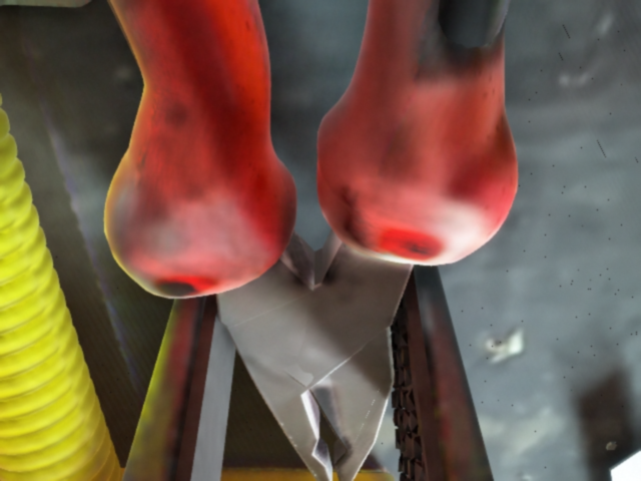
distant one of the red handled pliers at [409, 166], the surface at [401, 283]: the surface at [401, 283]
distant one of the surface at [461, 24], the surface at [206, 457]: the surface at [206, 457]
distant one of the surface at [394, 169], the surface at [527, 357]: the surface at [527, 357]
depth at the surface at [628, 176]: 130 mm
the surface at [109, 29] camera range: 115 mm
